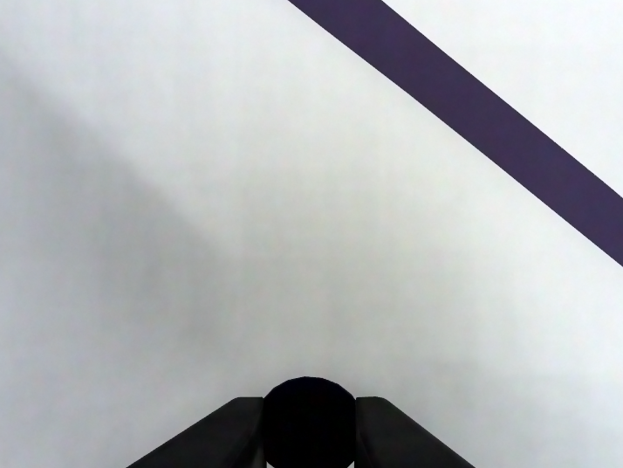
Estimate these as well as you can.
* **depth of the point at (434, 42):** 0.124 metres
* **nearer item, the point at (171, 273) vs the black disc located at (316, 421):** the black disc located at (316, 421)
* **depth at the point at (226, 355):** 0.132 metres
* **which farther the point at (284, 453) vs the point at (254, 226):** the point at (254, 226)
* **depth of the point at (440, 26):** 0.124 metres
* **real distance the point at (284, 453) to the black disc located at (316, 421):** 0.005 metres
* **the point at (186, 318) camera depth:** 0.132 metres
